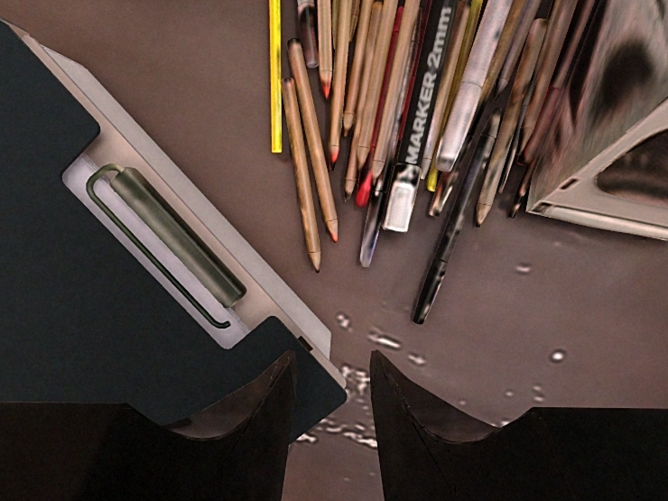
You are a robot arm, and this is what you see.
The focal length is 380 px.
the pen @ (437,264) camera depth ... 25.3 centimetres
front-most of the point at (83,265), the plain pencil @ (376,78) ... The point at (83,265)
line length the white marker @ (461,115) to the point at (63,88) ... 20.4 centimetres
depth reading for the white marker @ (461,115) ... 23.2 centimetres
